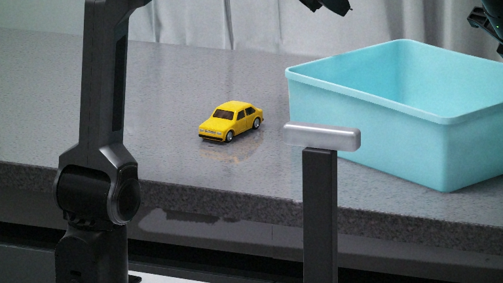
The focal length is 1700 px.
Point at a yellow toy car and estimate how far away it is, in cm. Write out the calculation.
Pixel: (224, 121)
Edge pixels: (221, 104), (236, 136)
Size in pixels = √((236 - 221)² + (136 - 104)²) = 35 px
Actual size ≈ 5.2 cm
Depth = focal length · actual size / size in pixels = 1700 · 5.2 / 35 = 252.6 cm
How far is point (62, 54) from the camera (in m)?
2.802
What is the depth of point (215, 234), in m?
2.196
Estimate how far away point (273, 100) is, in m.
2.524
